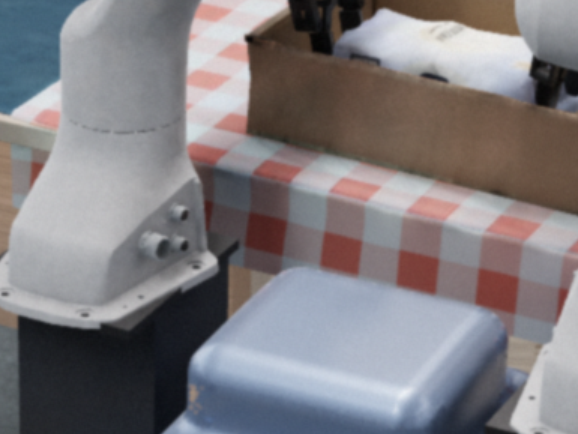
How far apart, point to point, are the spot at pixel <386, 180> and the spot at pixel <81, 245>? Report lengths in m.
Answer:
0.40 m
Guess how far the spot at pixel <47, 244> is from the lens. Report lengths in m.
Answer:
2.66 m
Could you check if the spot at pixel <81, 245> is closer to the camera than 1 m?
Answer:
no
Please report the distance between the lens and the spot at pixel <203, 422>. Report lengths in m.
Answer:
2.58 m
